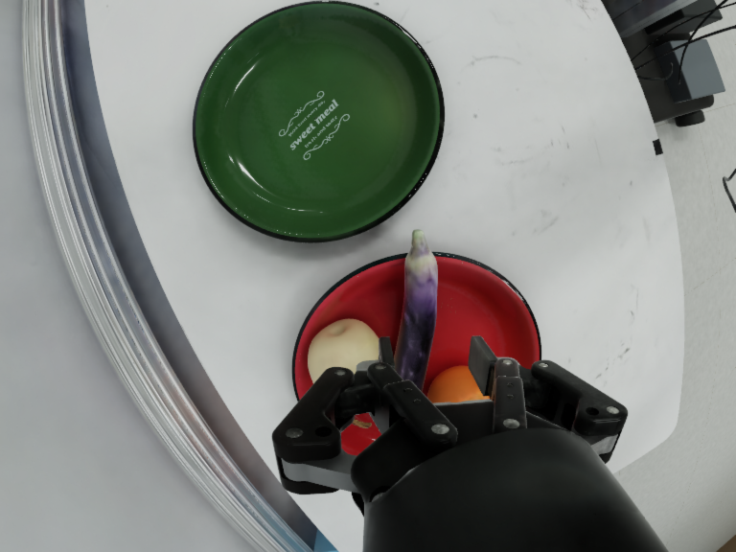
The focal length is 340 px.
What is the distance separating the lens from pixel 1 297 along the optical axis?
24.5cm

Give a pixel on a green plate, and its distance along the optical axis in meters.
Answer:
[331,149], 0.295 meters

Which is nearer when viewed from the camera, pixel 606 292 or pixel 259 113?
pixel 259 113

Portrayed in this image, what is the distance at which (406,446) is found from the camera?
10.6 cm

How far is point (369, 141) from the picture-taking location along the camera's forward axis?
11.55 inches

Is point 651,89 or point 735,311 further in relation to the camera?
point 735,311

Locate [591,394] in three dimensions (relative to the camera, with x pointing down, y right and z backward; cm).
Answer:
(5.0, 9.5, -11.9)

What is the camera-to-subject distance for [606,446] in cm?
10.3

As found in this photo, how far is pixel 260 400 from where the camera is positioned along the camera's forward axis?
1.182 ft

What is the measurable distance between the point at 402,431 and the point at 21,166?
0.60m

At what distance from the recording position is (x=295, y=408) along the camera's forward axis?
0.12 metres

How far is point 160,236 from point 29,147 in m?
0.34

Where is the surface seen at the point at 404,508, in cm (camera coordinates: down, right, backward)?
(5.2, 0.8, -6.5)

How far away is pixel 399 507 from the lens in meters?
0.07

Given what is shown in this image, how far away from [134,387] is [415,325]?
422mm

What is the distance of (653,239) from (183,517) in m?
0.75

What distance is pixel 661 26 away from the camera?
0.50m

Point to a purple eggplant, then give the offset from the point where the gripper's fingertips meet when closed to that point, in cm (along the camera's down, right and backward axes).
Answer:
(422, 327), offset (-0.4, 0.6, -7.0)

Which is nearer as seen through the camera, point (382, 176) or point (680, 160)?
point (382, 176)
